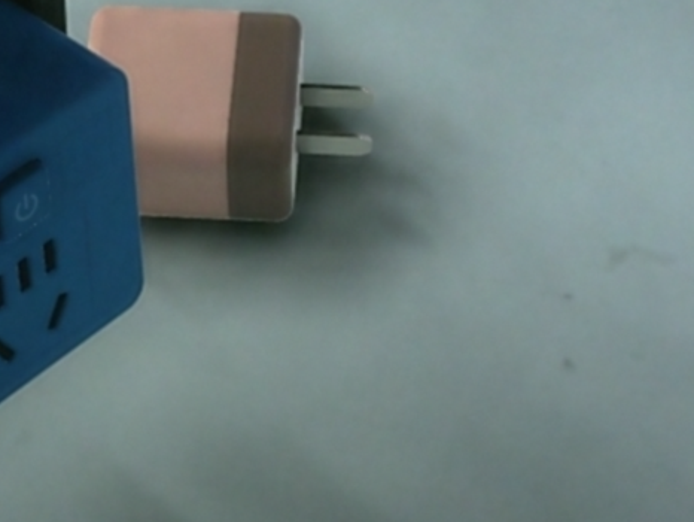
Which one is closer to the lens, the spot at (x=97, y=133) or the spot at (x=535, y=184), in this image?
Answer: The spot at (x=97, y=133)
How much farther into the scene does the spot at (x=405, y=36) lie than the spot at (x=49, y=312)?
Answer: 13.0 centimeters
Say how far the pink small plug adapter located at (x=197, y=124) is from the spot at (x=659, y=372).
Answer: 10.8 centimeters
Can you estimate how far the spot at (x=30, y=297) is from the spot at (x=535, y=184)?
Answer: 15.1 centimeters
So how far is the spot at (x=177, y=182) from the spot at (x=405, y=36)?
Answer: 7.3 centimeters
